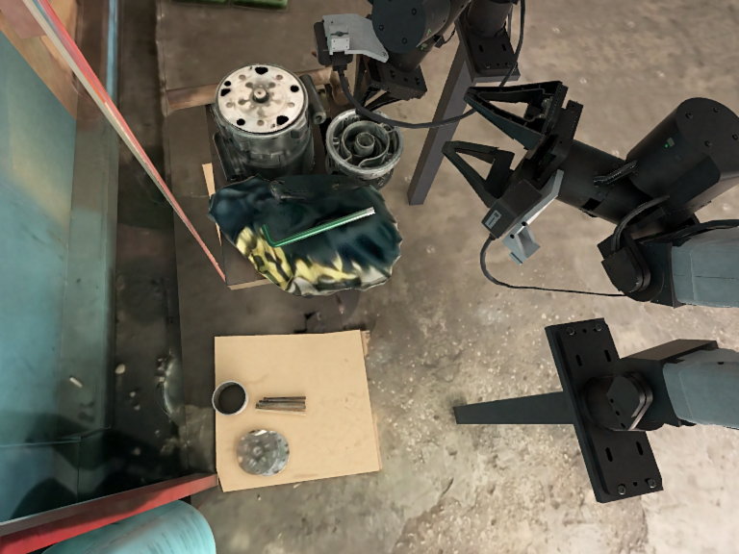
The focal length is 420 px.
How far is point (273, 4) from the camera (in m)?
1.43
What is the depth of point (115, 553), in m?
0.65
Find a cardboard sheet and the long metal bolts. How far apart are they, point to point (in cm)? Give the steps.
Cardboard sheet: at (351, 445), depth ≈ 99.5 cm
Long metal bolts: at (268, 402), depth ≈ 100.2 cm
Difference across the image ≈ 22.3 cm
Depth difference = 100.2 - 99.5 = 0.7 cm
Total distance = √(difference across the image² + depth difference²) = √(22.3² + 0.7²) = 22.3 cm
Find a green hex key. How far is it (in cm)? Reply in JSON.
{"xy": [323, 228], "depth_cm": 49.5}
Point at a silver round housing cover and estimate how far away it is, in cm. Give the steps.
Location: (360, 138)
Edge pixels: (326, 131), (398, 161)
Apparent size = √((398 - 326)² + (161 - 131)²) = 78 px
Actual size ≈ 10.8 cm
Depth = focal length · actual size / apparent size = 420 · 10.8 / 78 = 58.2 cm
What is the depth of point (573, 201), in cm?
40.3
